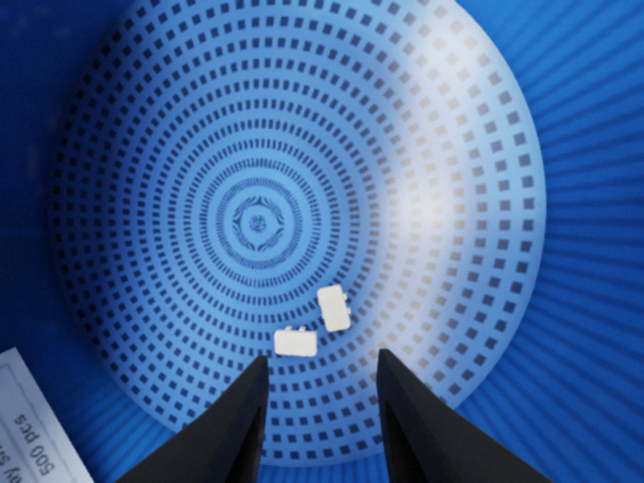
**What's the camera's distance to the surface at [421, 427]? Use centimetres. No need to be exact. Reply in plain English.**
7 cm.

**The surface at [476, 127] — depth? Use centimetres. No need to be exact. Reply in plain English.**
Approximately 16 cm.

**i need the depth for the surface at [193, 13]
Use centimetres. No need to be exact. Reply in plain English.**
18 cm.

**the depth at the surface at [186, 416]? Use centimetres. No need to be exact. Reply in plain English.**
The surface at [186, 416] sits about 21 cm away.

